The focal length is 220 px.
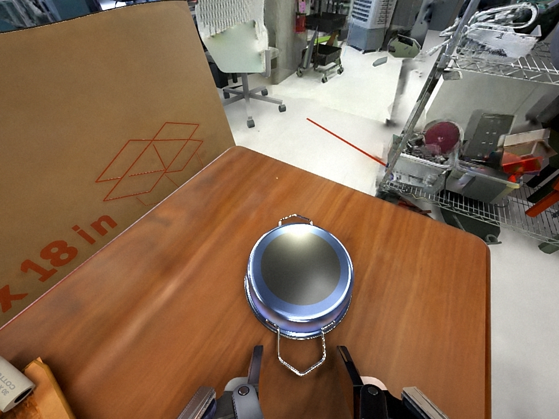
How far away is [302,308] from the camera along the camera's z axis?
15.9cm

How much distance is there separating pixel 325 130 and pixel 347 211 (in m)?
1.66

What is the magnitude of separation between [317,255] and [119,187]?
0.760 ft

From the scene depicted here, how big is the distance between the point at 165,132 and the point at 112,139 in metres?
0.06

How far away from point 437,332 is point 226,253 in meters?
0.20

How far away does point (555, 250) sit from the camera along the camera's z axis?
1033 millimetres

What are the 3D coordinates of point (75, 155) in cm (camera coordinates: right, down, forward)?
(-19.4, -5.1, 20.9)

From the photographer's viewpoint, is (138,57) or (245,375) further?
(138,57)

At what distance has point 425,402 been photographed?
4.04 inches

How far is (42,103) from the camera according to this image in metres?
0.18

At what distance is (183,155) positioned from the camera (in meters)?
0.31

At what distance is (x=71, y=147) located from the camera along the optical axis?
205mm

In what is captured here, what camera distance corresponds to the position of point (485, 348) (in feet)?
0.56

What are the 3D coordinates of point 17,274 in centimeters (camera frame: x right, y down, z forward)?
(-23.5, 5.8, 19.7)

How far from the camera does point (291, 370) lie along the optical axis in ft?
0.52

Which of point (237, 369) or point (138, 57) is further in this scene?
point (138, 57)

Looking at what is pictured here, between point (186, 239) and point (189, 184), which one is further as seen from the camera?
point (189, 184)
